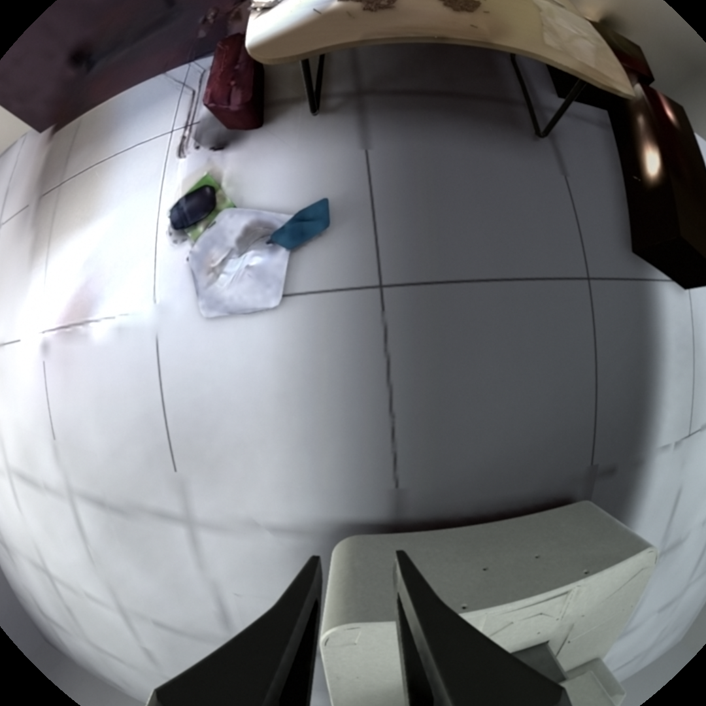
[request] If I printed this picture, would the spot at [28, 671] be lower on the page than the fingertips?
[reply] Yes
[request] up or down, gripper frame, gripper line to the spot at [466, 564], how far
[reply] Down: 0.258 metres
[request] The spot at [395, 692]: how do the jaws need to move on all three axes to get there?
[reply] Right: 0.050 metres, down: 0.427 metres and forward: 0.069 metres
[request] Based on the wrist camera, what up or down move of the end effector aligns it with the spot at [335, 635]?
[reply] Down: 0.268 metres
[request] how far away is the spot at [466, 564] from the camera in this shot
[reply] 0.332 metres
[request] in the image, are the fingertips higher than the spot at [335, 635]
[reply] Yes
